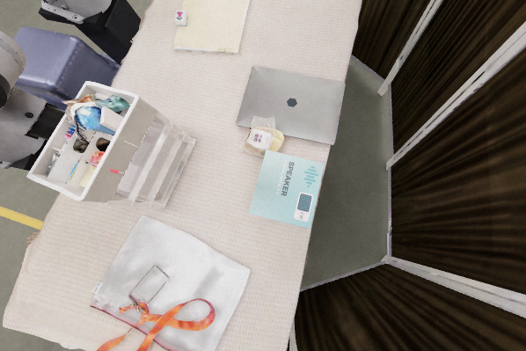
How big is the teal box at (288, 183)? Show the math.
Actual span ≈ 16.0 cm
Edges: (279, 221), (295, 156)
Apparent span = √((295 - 279)² + (221 - 156)²) = 67 px
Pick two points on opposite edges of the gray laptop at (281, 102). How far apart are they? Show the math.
Actual span ≈ 29.9 cm
Edges: (243, 95), (340, 114)
Apparent span = √((340 - 243)² + (114 - 95)²) = 99 px
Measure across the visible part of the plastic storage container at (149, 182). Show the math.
Actual span ≈ 20.9 cm
Edges: (90, 202), (140, 96)
Apparent span = √((140 - 90)² + (202 - 96)²) = 117 px
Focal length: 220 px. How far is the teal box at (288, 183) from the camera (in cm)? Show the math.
Depth = focal length × actual span / apparent span = 220 × 16.0 / 67 = 52.5 cm
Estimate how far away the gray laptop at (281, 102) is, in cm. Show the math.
Depth = focal length × actual span / apparent span = 220 × 29.9 / 99 = 66.4 cm
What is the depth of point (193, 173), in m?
0.622
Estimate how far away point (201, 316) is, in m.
0.535
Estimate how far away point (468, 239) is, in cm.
58.8
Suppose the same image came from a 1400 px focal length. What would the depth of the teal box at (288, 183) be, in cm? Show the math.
Depth = focal length × actual span / apparent span = 1400 × 16.0 / 67 = 334.3 cm
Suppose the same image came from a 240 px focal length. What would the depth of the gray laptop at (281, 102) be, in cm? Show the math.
Depth = focal length × actual span / apparent span = 240 × 29.9 / 99 = 72.5 cm
